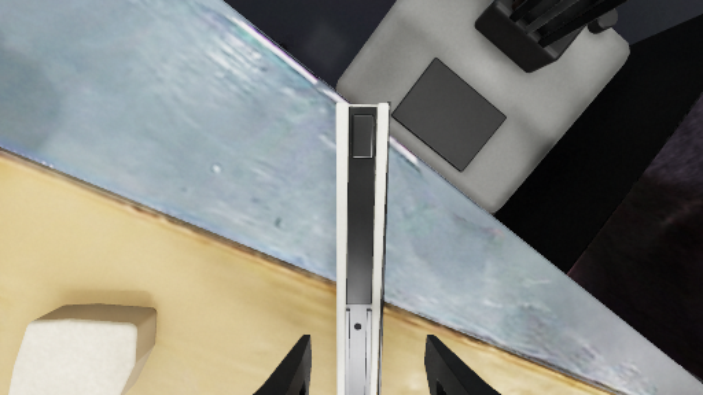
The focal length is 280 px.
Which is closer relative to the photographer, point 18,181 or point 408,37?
point 18,181

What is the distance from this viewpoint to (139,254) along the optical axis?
0.114 metres

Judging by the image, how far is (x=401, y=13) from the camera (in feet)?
1.867

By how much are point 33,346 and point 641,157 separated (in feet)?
2.480

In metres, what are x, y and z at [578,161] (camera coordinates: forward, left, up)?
(0.631, -0.513, 0.082)

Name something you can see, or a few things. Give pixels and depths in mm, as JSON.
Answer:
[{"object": "trimming knife", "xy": [367, 174], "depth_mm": 105}]

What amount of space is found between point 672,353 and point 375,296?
1.470 ft

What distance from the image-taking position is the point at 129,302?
11.7cm

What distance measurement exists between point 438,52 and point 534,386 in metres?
0.603

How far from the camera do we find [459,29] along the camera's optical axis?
57.3 cm

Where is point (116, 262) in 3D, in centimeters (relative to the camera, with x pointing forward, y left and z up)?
(11.5, 9.7, -2.7)

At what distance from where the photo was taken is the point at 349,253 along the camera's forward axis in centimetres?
10.9

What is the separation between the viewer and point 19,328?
11.8 cm

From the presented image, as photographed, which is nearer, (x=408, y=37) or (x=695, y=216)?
(x=695, y=216)

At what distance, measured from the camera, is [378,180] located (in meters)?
0.103

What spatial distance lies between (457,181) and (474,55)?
26.3 cm

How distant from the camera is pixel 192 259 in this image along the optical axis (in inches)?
4.52

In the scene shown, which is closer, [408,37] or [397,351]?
[397,351]
